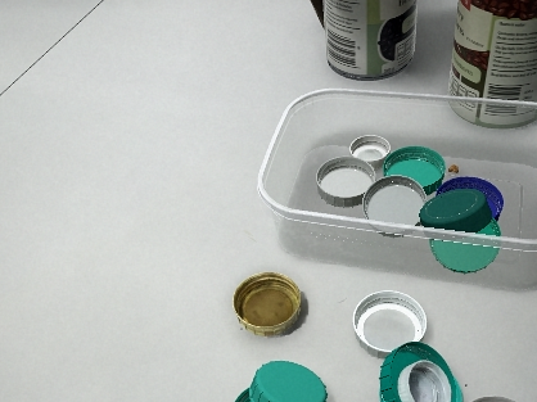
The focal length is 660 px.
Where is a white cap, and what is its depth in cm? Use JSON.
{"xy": [405, 321], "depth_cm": 38.0}
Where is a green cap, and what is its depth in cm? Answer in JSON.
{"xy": [415, 352], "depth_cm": 34.4}
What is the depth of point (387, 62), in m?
0.520
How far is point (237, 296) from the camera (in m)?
0.399
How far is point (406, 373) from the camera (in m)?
0.326
